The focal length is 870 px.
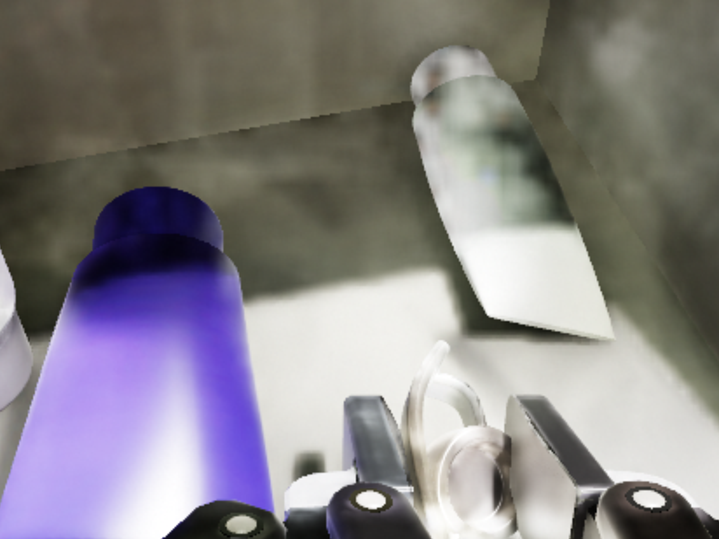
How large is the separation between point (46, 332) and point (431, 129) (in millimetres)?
130

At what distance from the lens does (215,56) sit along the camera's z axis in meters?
0.288

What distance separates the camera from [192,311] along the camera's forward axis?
201 millimetres

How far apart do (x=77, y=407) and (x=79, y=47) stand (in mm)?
140

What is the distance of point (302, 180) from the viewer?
0.291 m

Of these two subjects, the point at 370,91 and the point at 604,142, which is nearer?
the point at 604,142

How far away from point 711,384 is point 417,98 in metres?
0.126

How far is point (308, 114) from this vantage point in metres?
0.313

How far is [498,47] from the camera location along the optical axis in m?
0.314

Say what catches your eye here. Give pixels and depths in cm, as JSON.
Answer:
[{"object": "tube", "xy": [503, 259], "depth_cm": 23.6}]

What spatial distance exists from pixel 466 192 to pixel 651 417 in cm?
7.7

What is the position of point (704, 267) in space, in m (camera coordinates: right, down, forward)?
(0.088, 0.000, 0.239)

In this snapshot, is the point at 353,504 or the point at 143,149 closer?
the point at 353,504

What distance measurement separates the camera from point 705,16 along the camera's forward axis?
0.734 ft

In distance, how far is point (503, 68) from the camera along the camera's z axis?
321 mm

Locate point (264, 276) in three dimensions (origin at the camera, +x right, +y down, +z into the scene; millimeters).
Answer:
(-29, 2, 260)

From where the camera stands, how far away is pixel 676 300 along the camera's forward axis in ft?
0.830

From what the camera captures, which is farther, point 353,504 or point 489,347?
point 489,347
